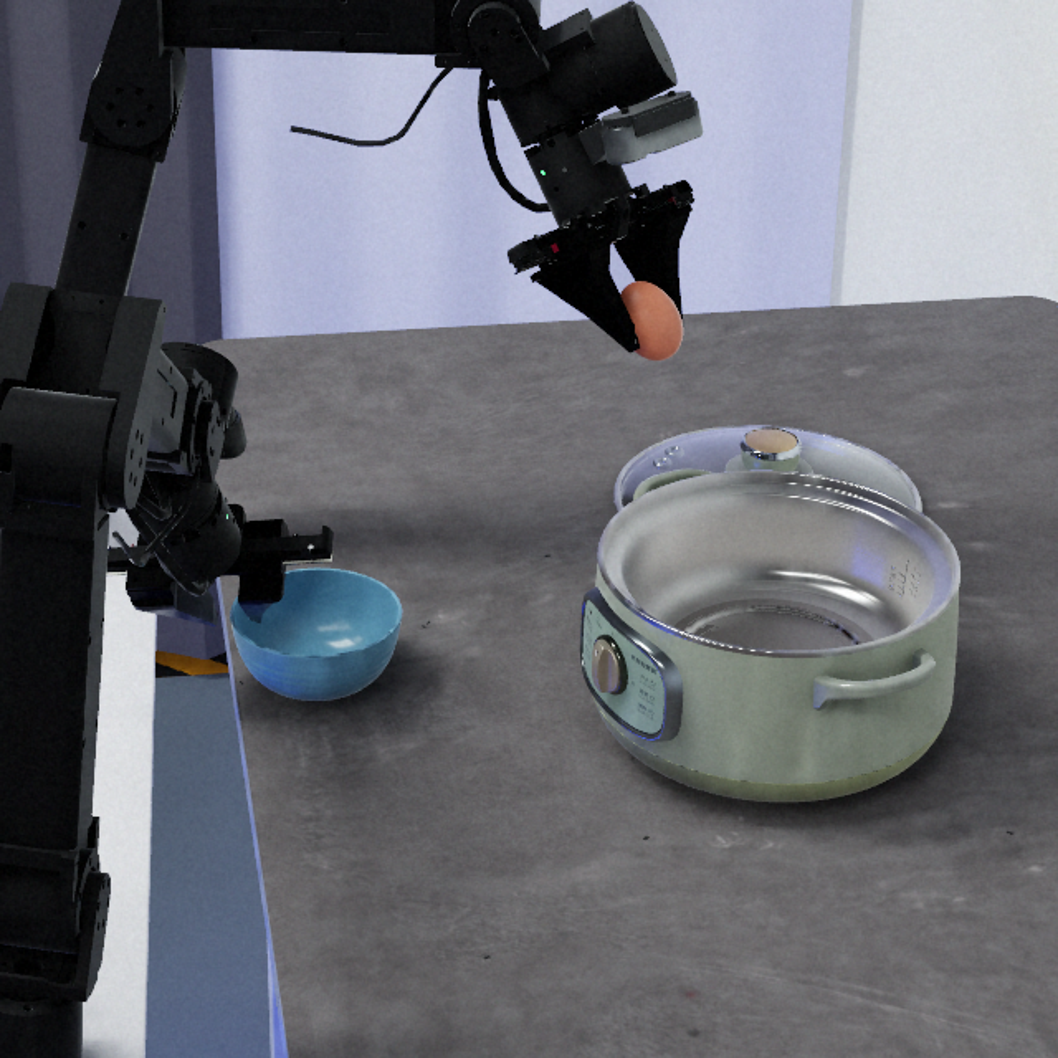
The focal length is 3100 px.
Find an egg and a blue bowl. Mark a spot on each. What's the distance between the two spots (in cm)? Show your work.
Egg: at (658, 326), depth ≈ 211.0 cm
Blue bowl: at (295, 637), depth ≈ 218.1 cm
Offset across the image ≈ 33.1 cm
Depth offset = 218.1 - 211.0 = 7.1 cm
Total distance = √(offset across the image² + depth offset²) = √(33.1² + 7.1²) = 33.9 cm
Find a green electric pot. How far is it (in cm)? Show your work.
Location: (759, 615)
Opposite edges: (580, 625), (956, 645)
Apparent size = √((956 - 580)² + (645 - 625)²) = 377 px
Physical size ≈ 24.7 cm
Depth = focal length × physical size / apparent size = 3100 × 24.7 / 377 = 203.1 cm
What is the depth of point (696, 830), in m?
2.006
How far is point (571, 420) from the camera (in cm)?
249.5
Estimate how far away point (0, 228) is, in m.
3.244
